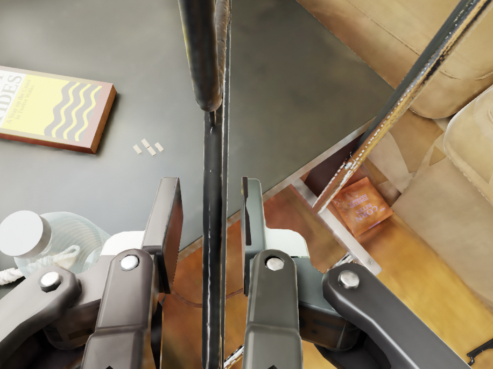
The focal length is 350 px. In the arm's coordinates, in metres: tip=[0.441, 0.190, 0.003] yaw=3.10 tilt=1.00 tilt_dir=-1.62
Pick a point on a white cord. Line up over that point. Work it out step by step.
White cord: at (1, 278)
Spot straight below the gripper: (218, 246)
Offset right in the image ~ -0.246 m
Offset up in the image ~ -0.001 m
Image right, in the arm's axes = (cos(yaw), sin(yaw)) = (cos(3.10), sin(3.10)) = (-0.999, 0.042)
Image up, in the arm's axes = (-sin(yaw), cos(yaw)) = (-0.042, -0.999)
Move = offset right * image right + offset up * image up = -0.246 * (-0.999, 0.042) + (-0.001) * (-0.042, -0.999) = (0.246, -0.009) m
New position = tip + move = (0.441, 0.190) + (0.246, -0.009) = (0.687, 0.181) m
Distance to move = sqrt(0.246**2 + (-0.009)**2) = 0.246 m
Lined up before moving (within 0.02 m)? 0.246 >= 0.02, so no
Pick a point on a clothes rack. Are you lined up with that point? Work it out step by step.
Clothes rack: at (465, 9)
Spot straight below the gripper: (218, 246)
Offset right in the image ~ 0.193 m
Offset up in the image ~ 0.179 m
Image right, in the arm's axes = (cos(yaw), sin(yaw)) = (cos(3.10), sin(3.10)) = (-0.999, 0.042)
Image up, in the arm's axes = (-sin(yaw), cos(yaw)) = (-0.042, -0.999)
Move = offset right * image right + offset up * image up = 0.193 * (-0.999, 0.042) + 0.179 * (-0.042, -0.999) = (-0.200, -0.171) m
New position = tip + move = (0.441, 0.190) + (-0.200, -0.171) = (0.241, 0.019) m
Distance to move = sqrt((-0.200)**2 + (-0.171)**2) = 0.263 m
Lined up (within 0.02 m)? 0.263 >= 0.02, so no
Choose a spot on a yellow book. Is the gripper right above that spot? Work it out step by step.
Yellow book: at (63, 117)
Spot straight below the gripper: (218, 246)
Offset right in the image ~ -0.214 m
Offset up in the image ~ 0.204 m
Image right, in the arm's axes = (cos(yaw), sin(yaw)) = (cos(3.10), sin(3.10)) = (-0.999, 0.042)
Image up, in the arm's axes = (-sin(yaw), cos(yaw)) = (-0.042, -0.999)
Move = offset right * image right + offset up * image up = -0.214 * (-0.999, 0.042) + 0.204 * (-0.042, -0.999) = (0.205, -0.213) m
New position = tip + move = (0.441, 0.190) + (0.205, -0.213) = (0.646, -0.023) m
Distance to move = sqrt(0.205**2 + (-0.213)**2) = 0.296 m
Lined up (within 0.02 m)? 0.296 >= 0.02, so no
